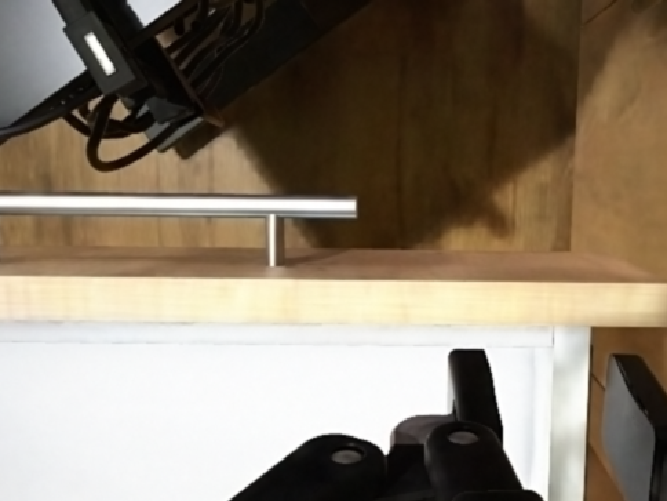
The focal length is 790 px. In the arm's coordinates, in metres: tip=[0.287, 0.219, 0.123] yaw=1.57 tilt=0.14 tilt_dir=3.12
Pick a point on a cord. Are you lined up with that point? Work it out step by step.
Cord: at (17, 129)
Spot straight below the gripper: (482, 284)
Error right in the picture ≈ -0.215 m
Error up in the picture ≈ 0.059 m
Picture right, in the arm's axes = (cos(yaw), sin(yaw)) = (cos(1.57), sin(1.57)) = (0.001, 1.000)
Picture up, in the arm's axes = (-sin(yaw), cos(yaw)) = (-1.000, 0.001)
Move = error right × picture right + error up × picture up = -0.215 × (0.001, 1.000) + 0.059 × (-1.000, 0.001) = (-0.059, -0.215) m
Goal = tip + move = (0.287, 0.219) + (-0.059, -0.215) = (0.228, 0.004) m
Distance to move = √((-0.059)² + (-0.215)²) = 0.223 m
Lined up (within 0.02 m)? 0.223 ≥ 0.02, so no
